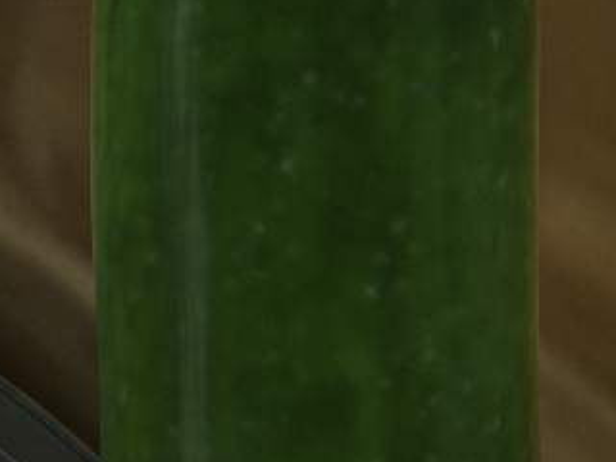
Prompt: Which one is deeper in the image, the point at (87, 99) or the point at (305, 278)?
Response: the point at (87, 99)

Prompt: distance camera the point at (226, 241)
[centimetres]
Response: 12.7 centimetres

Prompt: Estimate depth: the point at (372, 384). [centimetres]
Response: 12.7 centimetres

